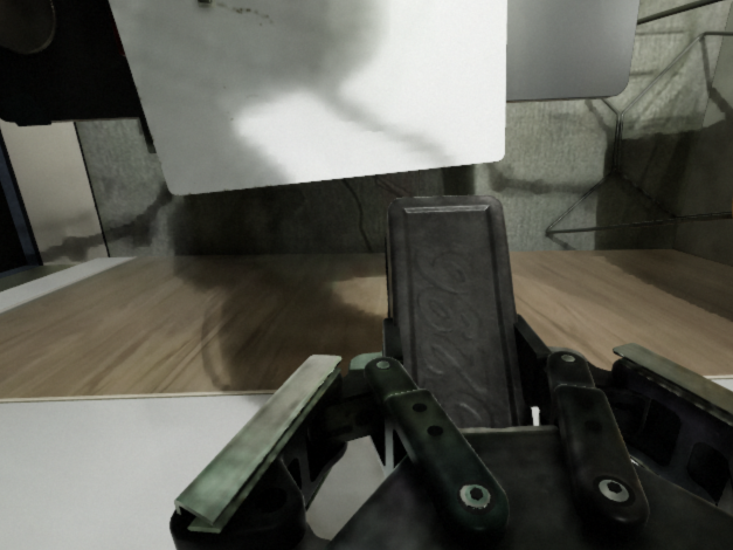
The z-distance from the camera to the surface at (559,504) is 7.0 centimetres.
Looking at the surface at (493,451) and the surface at (338,256), what sits nearer the lens is the surface at (493,451).
Depth-wise, of the surface at (559,77) and the surface at (340,236), the nearer is the surface at (559,77).
When the surface at (303,483) and the surface at (644,74) are compared by camera distance, the farther is the surface at (644,74).
The distance separating the surface at (303,483) and the surface at (559,77) is roughly 43.0 centimetres.
